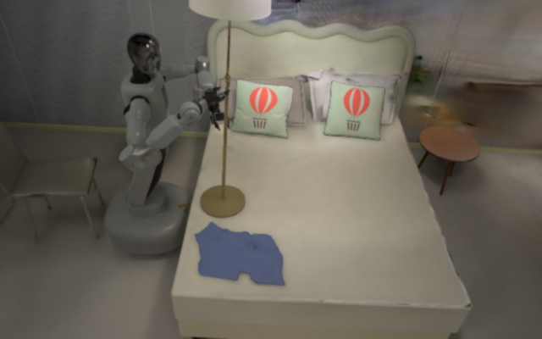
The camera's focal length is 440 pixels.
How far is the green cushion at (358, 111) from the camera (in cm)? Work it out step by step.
Real size ≈ 40.4 cm
Endpoints: (328, 108), (381, 115)
Size in the image = √((381 - 328)² + (115 - 108)²) = 53 px
Distance from the camera = focal length · real size / size in the image = 440 · 40.4 / 53 = 335.4 cm
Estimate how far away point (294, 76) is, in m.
3.572
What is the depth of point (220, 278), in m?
2.270
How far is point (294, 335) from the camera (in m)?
2.422
